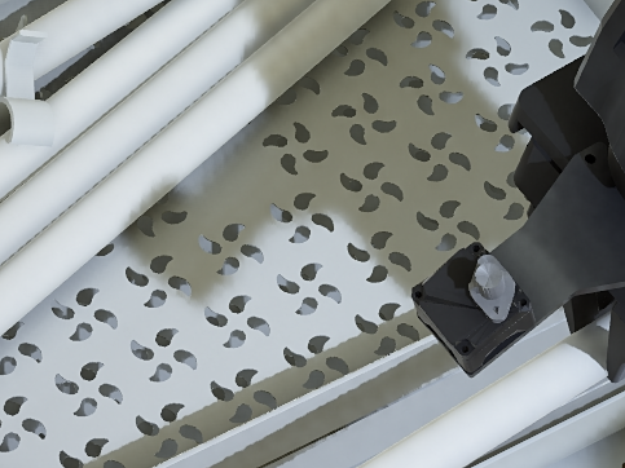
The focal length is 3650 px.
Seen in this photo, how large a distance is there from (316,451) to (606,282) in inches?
7.60

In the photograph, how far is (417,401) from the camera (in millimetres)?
1227

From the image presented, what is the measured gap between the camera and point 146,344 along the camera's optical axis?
1.204m

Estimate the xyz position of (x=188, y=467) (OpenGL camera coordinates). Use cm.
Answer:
(-3.9, -7.4, -115.4)

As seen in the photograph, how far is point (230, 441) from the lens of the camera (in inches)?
45.60

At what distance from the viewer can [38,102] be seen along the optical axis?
1.226 m

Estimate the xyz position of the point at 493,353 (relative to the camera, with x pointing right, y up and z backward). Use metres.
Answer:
(0.051, -0.034, -1.038)

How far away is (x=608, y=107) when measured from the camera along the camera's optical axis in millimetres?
1048

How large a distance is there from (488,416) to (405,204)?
0.505 feet

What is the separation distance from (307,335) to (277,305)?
1.5 centimetres

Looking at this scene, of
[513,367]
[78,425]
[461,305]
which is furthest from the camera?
[513,367]

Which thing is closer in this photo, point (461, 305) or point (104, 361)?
point (461, 305)

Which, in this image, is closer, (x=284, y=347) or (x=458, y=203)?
(x=284, y=347)

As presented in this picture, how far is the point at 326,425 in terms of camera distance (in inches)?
47.15

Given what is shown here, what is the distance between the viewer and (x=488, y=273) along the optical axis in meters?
1.012

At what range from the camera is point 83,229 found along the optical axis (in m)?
1.206

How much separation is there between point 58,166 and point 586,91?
9.20 inches

